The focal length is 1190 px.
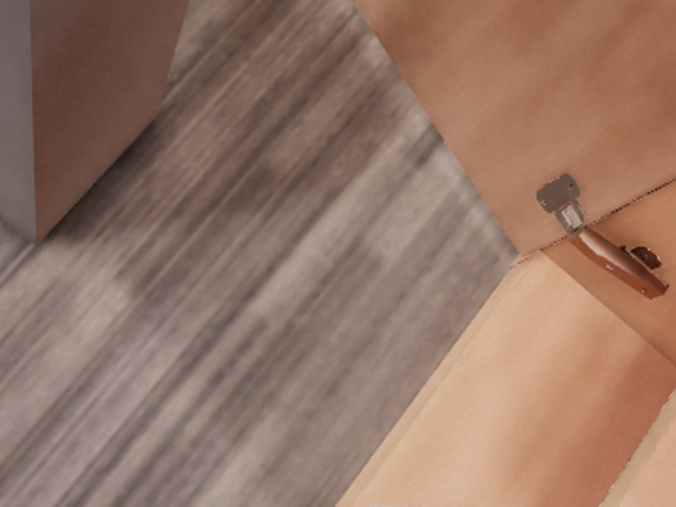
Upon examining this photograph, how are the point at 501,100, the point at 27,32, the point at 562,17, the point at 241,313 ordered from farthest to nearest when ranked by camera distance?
1. the point at 241,313
2. the point at 501,100
3. the point at 562,17
4. the point at 27,32

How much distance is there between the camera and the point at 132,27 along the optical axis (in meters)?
0.67

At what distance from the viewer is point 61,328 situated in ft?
3.00

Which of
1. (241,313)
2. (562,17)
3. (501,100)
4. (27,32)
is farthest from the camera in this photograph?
(241,313)

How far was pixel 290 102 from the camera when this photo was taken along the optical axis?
99.6cm

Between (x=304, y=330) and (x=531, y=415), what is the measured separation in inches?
7.64

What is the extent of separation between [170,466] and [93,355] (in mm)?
103

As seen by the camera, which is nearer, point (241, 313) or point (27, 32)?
point (27, 32)

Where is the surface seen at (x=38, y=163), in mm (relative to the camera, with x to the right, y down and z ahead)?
(-175, -53, 713)

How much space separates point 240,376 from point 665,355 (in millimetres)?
343

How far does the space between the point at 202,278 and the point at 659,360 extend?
1.230 ft

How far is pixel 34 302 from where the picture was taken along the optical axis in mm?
915

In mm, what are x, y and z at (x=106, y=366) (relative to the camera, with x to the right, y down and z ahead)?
(-175, 86, 918)

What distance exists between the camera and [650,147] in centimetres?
73.0

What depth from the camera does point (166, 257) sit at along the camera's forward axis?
0.95m

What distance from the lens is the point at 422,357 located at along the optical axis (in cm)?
97.8

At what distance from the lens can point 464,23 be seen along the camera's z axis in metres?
0.84

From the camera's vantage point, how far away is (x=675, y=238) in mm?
794

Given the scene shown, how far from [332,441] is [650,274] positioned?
0.28 metres

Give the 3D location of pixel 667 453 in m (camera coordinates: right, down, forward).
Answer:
(0.140, 0.085, 0.494)

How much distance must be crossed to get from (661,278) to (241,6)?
416 millimetres

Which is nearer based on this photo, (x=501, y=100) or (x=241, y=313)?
(x=501, y=100)
